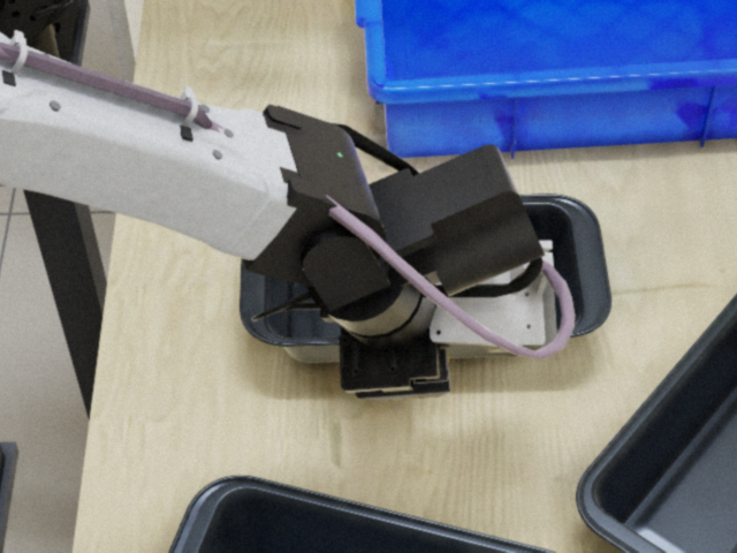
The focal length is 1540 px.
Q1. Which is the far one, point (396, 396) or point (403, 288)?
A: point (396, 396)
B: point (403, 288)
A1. A

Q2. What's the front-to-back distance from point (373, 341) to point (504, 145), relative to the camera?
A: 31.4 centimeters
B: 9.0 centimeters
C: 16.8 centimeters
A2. A

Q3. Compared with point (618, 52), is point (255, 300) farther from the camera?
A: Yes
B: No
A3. B

